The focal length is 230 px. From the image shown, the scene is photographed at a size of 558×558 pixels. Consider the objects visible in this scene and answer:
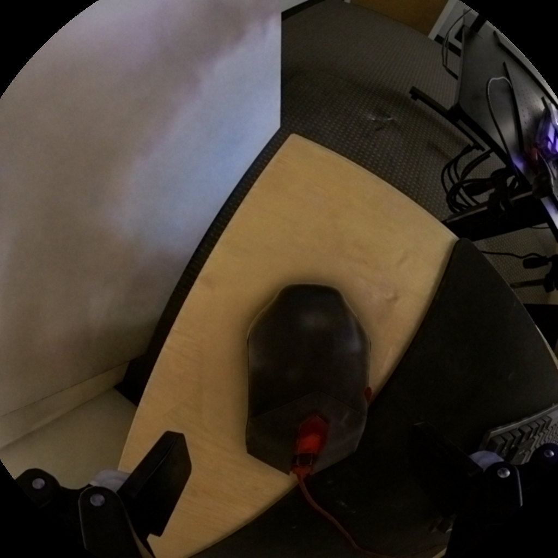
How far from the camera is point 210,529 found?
0.118 meters

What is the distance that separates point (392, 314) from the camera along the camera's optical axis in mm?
129

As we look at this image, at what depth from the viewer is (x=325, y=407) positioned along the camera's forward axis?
89 mm

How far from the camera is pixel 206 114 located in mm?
453

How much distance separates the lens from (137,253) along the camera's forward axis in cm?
52.7

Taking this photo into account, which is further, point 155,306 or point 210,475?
point 155,306

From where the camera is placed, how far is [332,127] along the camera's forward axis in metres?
0.929

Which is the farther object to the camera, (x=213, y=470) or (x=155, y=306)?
(x=155, y=306)

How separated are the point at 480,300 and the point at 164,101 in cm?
55.5

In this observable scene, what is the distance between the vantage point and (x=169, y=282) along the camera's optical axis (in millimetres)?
801

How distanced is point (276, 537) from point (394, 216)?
0.294m

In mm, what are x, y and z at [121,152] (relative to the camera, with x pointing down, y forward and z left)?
(-233, 305, 290)

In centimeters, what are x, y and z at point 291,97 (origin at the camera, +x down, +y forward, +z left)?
(-95.5, 93.8, -6.4)

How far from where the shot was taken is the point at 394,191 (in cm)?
13.3

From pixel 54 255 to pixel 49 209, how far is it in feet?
0.302

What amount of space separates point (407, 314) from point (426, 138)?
137.4 centimetres

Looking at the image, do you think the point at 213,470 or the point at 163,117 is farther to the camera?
the point at 163,117
